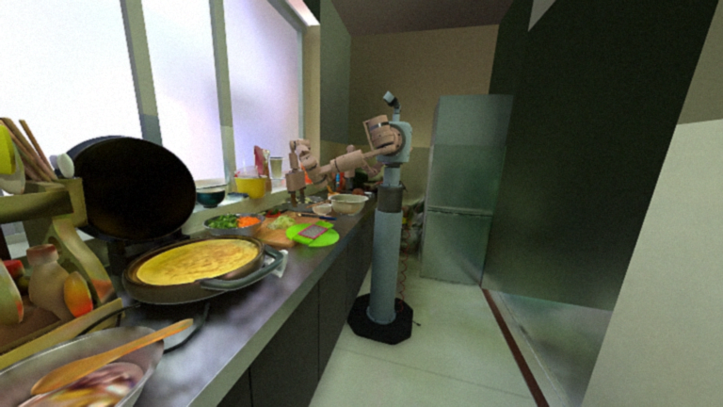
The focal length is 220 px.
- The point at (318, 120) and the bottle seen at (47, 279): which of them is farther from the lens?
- The farther one is the point at (318, 120).
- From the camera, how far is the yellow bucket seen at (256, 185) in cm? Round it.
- Approximately 124 centimetres.
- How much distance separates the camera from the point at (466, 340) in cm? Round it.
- Looks like 142 centimetres.
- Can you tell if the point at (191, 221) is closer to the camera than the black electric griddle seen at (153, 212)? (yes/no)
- no
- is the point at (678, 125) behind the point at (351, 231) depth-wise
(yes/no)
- no
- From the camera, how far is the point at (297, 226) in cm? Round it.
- Estimated at 111 centimetres.
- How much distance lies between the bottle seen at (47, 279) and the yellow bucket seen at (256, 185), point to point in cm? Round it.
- Close to 85 centimetres.
